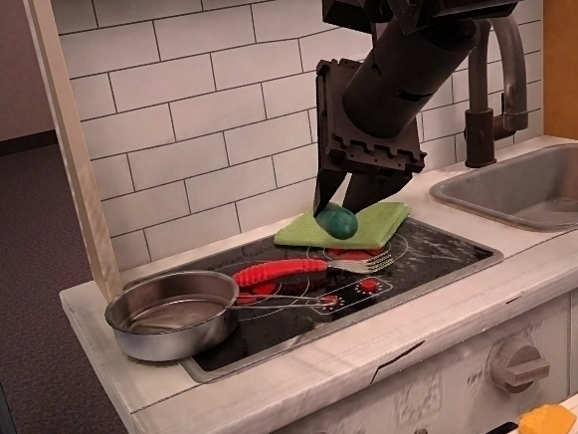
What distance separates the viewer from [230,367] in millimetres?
442

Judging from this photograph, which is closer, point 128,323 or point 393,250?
point 128,323

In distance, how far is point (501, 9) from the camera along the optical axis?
1.395 feet

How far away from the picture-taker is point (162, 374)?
453 millimetres

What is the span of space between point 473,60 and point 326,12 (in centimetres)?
27.4

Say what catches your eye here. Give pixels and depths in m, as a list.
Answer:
- red handled fork (352,267): 0.555 m
- oven knob (518,360): 0.505 m
- silver pot (201,296): 0.537 m

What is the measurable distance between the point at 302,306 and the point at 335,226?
112 mm

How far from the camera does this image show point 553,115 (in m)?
0.86

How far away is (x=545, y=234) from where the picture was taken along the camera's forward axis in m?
0.59

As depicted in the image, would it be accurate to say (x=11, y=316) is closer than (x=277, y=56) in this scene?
No

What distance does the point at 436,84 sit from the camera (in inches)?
18.14

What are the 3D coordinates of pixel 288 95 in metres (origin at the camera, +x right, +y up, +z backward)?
(-0.001, 0.125, -0.674)

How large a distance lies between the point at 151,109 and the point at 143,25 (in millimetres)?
75

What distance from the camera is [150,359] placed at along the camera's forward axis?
0.46 meters

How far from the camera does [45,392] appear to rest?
5.341 feet

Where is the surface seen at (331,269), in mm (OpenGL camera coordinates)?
(37, -45, -566)

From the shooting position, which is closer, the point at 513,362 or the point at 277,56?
the point at 513,362

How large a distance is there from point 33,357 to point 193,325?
152.3cm
